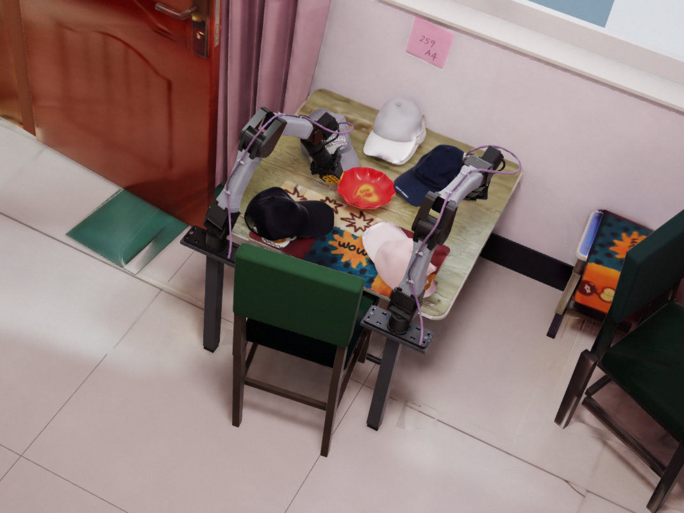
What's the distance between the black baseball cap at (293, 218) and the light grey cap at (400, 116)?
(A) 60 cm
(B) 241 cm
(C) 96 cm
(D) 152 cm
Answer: A
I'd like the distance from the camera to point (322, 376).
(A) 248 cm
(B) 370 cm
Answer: B
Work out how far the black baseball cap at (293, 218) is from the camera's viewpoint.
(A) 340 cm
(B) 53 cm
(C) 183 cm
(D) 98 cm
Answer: A
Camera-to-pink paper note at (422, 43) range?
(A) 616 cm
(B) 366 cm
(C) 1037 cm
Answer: B
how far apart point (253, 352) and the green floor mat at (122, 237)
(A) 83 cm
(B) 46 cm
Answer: A
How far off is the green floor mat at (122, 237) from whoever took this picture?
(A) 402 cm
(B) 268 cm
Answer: A
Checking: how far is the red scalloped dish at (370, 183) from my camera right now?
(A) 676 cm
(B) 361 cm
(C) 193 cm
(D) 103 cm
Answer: B
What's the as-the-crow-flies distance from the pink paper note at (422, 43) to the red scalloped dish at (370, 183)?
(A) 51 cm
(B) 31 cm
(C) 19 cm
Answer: A
